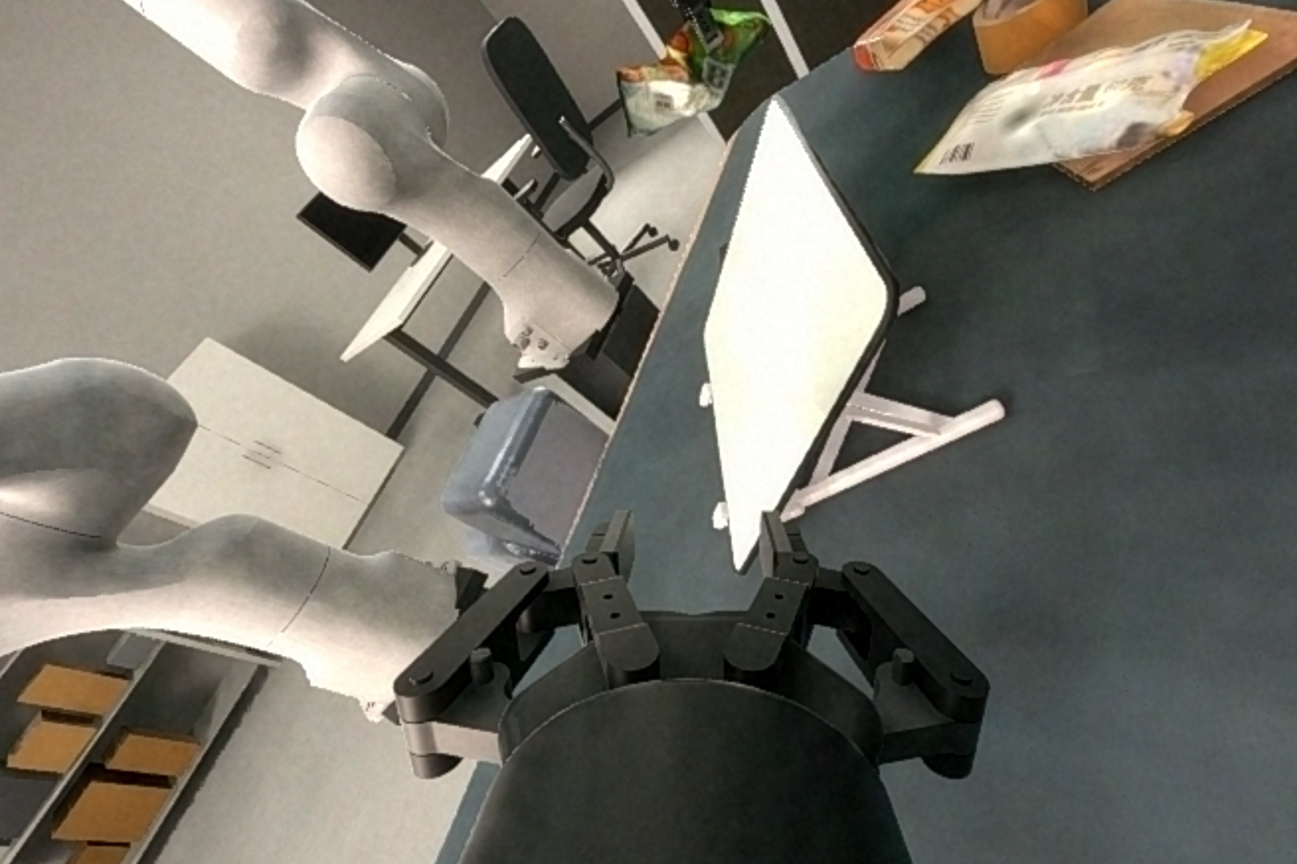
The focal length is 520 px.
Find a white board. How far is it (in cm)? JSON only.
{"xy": [799, 348], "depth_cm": 29.7}
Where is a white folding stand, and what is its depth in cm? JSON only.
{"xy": [928, 430], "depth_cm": 34.4}
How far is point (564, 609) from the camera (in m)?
0.167
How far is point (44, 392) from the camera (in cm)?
37.8
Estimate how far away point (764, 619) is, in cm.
13.3
